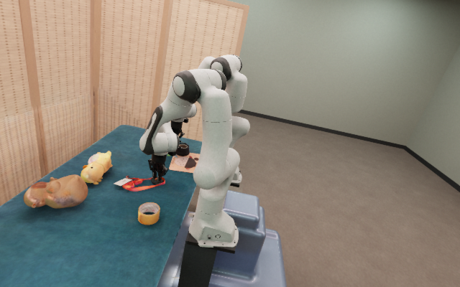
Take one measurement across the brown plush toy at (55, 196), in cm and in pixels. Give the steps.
True size ≈ 13.4 cm
Edges: (53, 178), (57, 208)
Apparent size = sqrt((57 - 53)^2 + (208 - 178)^2) = 30 px
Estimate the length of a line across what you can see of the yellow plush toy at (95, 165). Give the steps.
True size ≈ 10.7 cm
Edges: (88, 159), (104, 172)
Apparent size = sqrt((104 - 88)^2 + (172 - 159)^2) = 21 px
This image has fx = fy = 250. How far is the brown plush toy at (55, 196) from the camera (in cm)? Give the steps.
Depth = focal length * true size / apparent size = 250 * 13.4 / 30 = 111.7 cm
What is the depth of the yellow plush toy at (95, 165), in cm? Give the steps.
Depth = focal length * true size / apparent size = 250 * 10.7 / 21 = 127.4 cm
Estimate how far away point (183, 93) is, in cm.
87.6
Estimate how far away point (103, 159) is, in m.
1.330
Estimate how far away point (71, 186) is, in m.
1.052
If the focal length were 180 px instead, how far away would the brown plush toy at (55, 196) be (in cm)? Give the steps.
Depth = focal length * true size / apparent size = 180 * 13.4 / 30 = 80.4 cm
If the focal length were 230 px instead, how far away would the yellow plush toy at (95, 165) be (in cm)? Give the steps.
Depth = focal length * true size / apparent size = 230 * 10.7 / 21 = 117.2 cm
